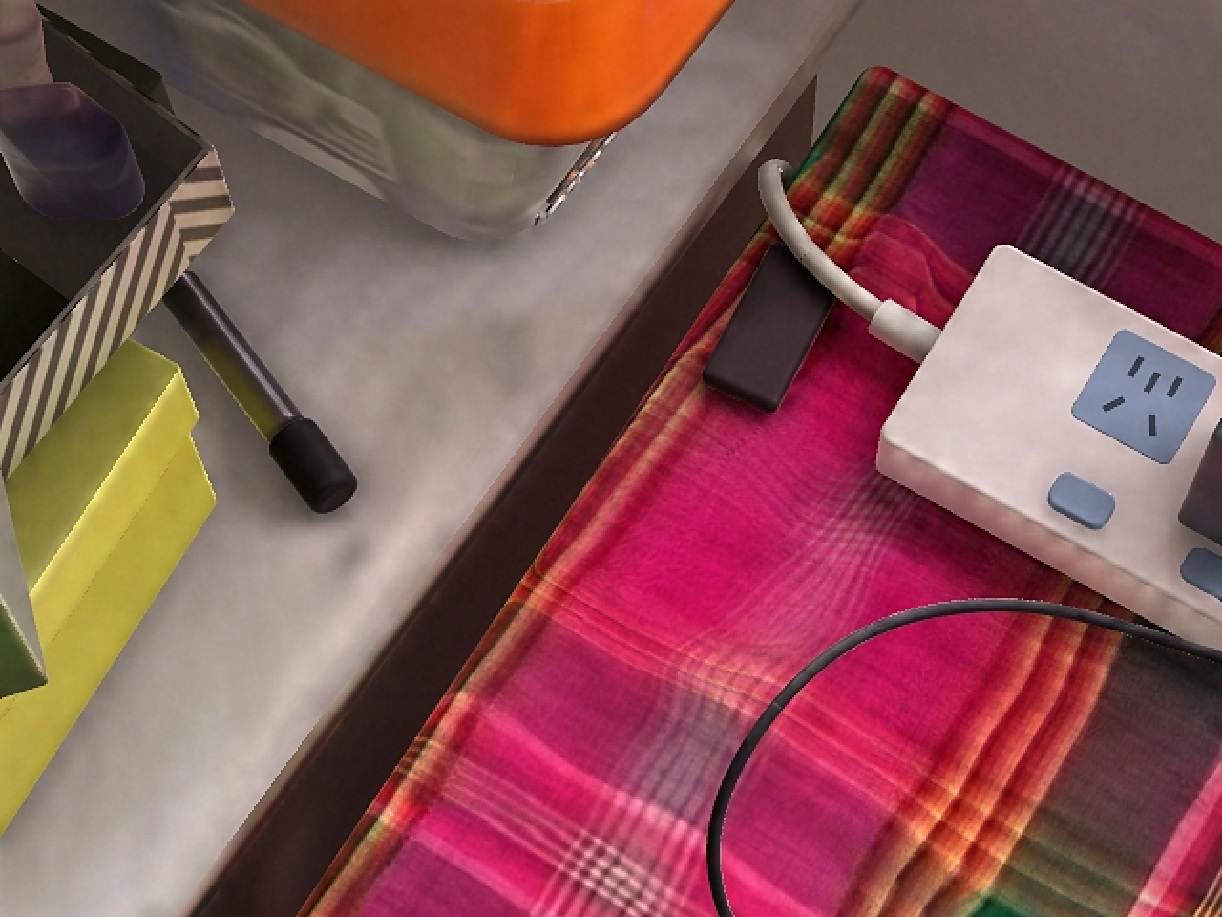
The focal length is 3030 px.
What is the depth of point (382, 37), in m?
0.790
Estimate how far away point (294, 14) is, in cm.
80.8
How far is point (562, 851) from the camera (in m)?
0.873
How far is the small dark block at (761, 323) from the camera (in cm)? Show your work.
True size ≈ 2.6 cm
Edges: (735, 309), (809, 349)
Size in the image = √((809 - 735)² + (349 - 309)²) = 84 px
Distance from the camera = focal length · true size / size in the image = 3030 · 2.6 / 84 = 93.8 cm
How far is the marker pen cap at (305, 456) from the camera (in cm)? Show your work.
True size ≈ 2.9 cm
Edges: (283, 426), (341, 504)
Size in the image = √((341 - 283)² + (504 - 426)²) = 97 px
Distance from the camera = focal length · true size / size in the image = 3030 · 2.9 / 97 = 90.6 cm
